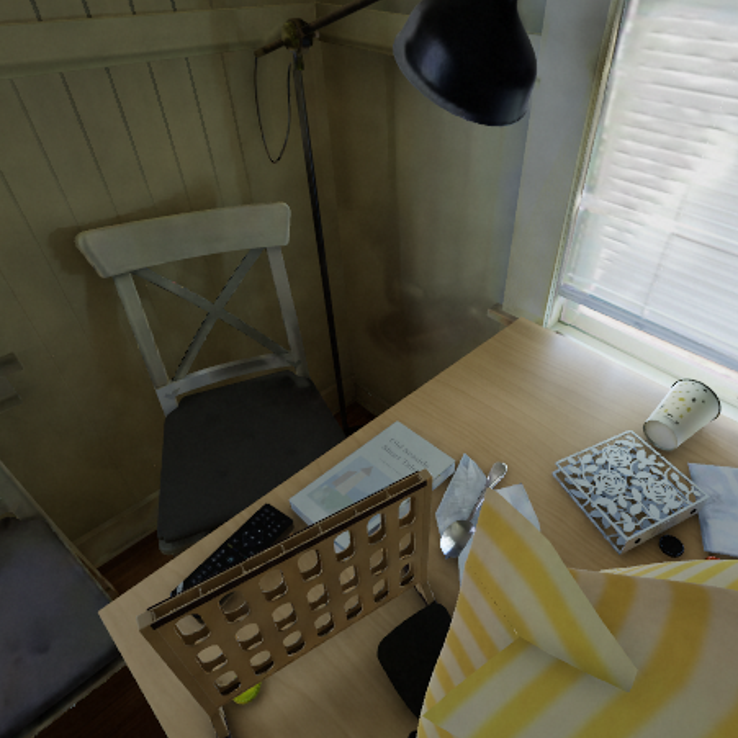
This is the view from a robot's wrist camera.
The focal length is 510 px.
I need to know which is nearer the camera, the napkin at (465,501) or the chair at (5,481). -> the napkin
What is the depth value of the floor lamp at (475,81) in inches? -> Estimated at 24.4 inches.
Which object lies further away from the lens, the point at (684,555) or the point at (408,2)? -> the point at (408,2)
